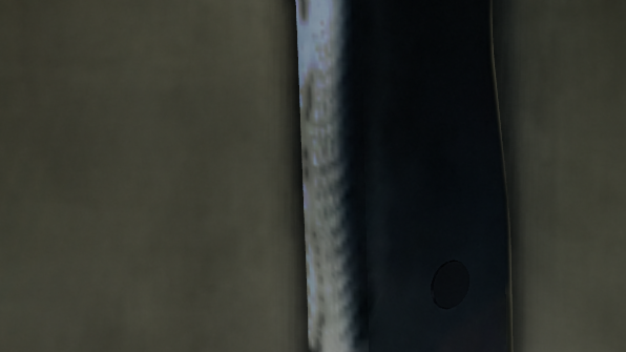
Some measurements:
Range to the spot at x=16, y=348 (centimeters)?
11.3 centimeters.

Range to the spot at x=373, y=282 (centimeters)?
12.2 centimeters.

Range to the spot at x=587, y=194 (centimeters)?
12.5 centimeters.

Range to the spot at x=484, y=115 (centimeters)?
12.7 centimeters.

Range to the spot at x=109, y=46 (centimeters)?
11.4 centimeters.

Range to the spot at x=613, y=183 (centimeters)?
12.1 centimeters.

